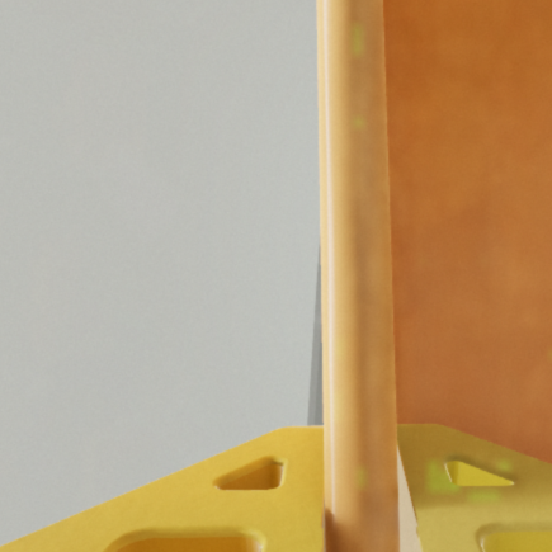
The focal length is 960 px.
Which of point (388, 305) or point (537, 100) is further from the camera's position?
point (537, 100)

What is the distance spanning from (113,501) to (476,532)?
0.03 m

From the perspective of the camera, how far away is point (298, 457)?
0.08m

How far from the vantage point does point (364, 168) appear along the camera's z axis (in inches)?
3.04

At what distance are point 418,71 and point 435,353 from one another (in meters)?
0.04

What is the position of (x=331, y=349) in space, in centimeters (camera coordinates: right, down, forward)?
(0.4, 0.6, 7.5)

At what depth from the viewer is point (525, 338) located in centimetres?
14.3

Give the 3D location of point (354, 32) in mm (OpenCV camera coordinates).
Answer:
(7, -20, 79)

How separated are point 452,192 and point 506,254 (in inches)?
0.50

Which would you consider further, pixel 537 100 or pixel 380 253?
pixel 537 100

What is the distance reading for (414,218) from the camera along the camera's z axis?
0.477 feet

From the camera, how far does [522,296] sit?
0.473 ft

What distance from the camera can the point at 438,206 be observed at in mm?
146

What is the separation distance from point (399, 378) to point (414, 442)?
5.6cm

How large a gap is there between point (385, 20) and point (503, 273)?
44 millimetres

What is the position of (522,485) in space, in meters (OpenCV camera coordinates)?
(0.020, 0.017, 0.076)

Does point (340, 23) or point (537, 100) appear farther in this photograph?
point (537, 100)

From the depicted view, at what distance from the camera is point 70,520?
7.3cm

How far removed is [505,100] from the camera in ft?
0.49

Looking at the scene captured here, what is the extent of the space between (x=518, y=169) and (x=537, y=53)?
20 mm

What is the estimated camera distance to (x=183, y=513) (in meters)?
0.07
